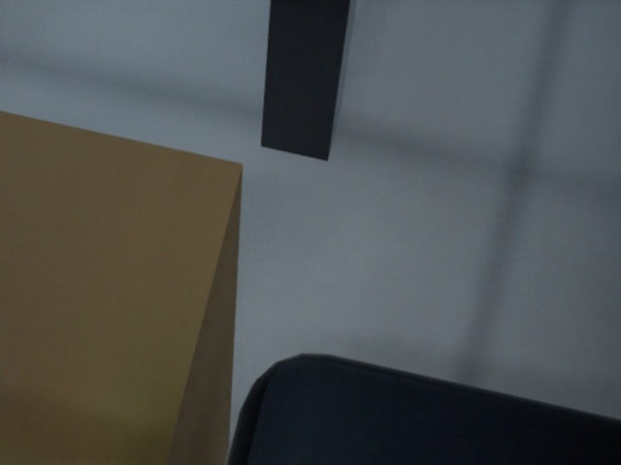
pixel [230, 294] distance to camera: 82.3 cm
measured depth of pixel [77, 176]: 73.4 cm
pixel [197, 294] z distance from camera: 71.7 cm
